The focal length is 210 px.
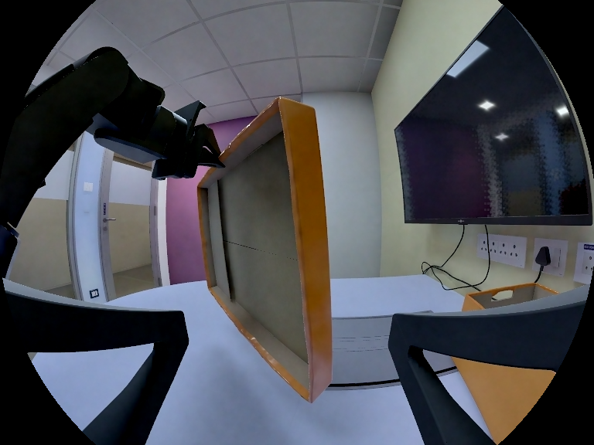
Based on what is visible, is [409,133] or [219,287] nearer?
[219,287]

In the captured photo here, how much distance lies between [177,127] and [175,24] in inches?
62.22

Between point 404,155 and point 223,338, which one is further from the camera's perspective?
point 404,155

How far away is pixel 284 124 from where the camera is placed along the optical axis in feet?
0.412

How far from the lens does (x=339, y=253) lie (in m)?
1.910

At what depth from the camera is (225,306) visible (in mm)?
367

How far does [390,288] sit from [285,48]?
1812 millimetres

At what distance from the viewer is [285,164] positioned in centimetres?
18.4

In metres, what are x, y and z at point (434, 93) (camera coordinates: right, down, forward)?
(0.517, -0.485, 0.551)

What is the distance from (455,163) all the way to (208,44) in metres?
1.796

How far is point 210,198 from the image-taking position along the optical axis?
434 millimetres

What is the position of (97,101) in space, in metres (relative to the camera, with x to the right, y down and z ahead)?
(-0.150, -0.091, 0.084)

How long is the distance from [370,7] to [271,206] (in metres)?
1.568

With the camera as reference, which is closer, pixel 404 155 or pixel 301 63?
pixel 404 155

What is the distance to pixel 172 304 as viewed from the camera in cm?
62.2

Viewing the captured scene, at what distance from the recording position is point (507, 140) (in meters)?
0.285

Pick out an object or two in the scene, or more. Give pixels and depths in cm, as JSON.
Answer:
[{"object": "orange box lid", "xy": [277, 283], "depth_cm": 22.2}, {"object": "multi socket plate", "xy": [508, 246], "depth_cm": 38.2}, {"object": "wall mounted black tv", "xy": [483, 121], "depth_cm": 35.7}]

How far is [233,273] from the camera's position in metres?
0.363
